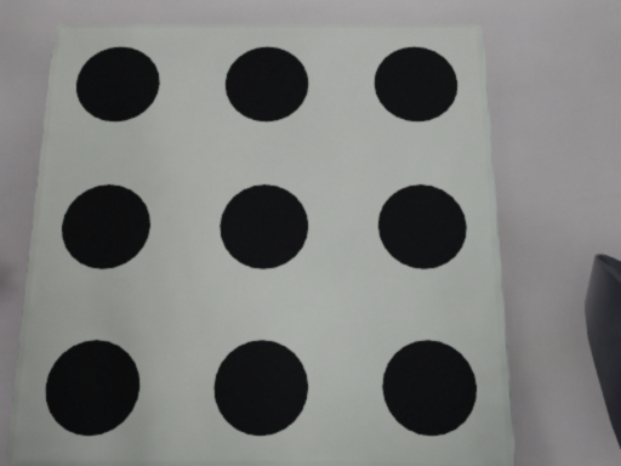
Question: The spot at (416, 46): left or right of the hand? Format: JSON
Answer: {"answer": "right"}

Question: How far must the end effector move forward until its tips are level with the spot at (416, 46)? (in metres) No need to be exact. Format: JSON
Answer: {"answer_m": 0.01}

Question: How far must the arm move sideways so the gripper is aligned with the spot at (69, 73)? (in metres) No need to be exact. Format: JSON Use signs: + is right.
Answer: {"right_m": -0.03}

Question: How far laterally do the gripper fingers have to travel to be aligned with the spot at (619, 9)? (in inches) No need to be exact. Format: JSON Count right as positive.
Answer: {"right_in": 3}

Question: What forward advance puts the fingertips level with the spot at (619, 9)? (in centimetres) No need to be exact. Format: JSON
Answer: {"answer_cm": 8}

